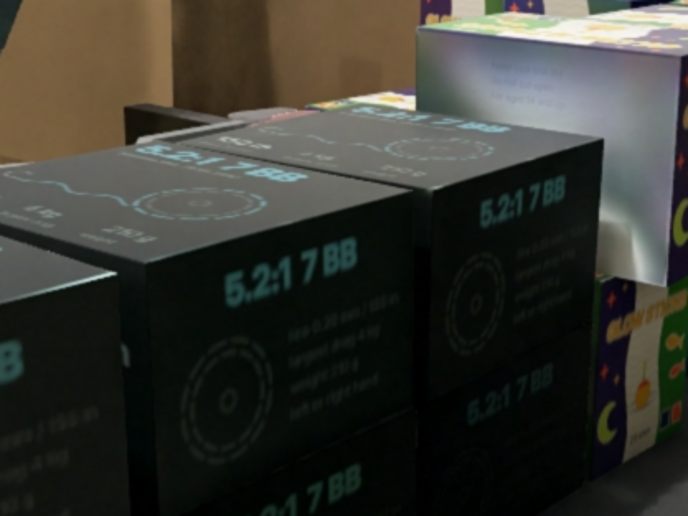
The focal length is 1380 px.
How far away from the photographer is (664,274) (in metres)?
0.545

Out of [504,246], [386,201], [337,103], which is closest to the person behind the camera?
[386,201]

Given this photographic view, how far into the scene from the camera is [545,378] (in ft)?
1.752

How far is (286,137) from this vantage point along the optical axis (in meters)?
0.533

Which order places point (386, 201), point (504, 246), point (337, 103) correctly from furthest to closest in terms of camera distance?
point (337, 103) > point (504, 246) > point (386, 201)

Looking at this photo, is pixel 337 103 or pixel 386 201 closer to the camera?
pixel 386 201

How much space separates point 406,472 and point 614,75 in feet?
0.602

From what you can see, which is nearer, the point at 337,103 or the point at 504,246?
the point at 504,246

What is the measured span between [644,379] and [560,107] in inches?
5.05

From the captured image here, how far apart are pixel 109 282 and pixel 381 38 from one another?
2.841ft

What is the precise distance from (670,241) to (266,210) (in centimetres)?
19.6

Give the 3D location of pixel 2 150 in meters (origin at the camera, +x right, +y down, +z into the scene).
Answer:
(-0.433, -0.136, 1.782)

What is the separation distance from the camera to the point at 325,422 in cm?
43.4

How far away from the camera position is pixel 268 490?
415 mm

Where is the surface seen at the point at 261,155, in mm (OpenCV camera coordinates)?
(-30, -37, 501)

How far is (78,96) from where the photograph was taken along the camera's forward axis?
5.406 feet

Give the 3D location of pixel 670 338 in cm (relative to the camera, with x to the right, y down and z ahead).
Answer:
(14.6, 3.6, 60.7)

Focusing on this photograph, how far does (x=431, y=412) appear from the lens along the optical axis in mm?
478

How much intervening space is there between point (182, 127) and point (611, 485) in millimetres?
801

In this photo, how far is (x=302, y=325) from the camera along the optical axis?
41.7cm

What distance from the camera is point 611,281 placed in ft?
1.833

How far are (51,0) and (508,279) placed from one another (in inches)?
49.36

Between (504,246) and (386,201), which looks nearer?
(386,201)
